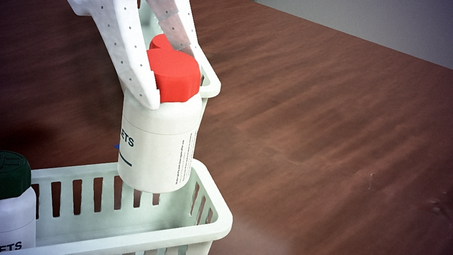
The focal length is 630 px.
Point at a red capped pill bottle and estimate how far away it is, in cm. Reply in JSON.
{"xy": [153, 170], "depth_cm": 36.2}
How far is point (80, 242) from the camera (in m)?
0.357
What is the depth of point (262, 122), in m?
0.607
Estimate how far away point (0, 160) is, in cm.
36.1
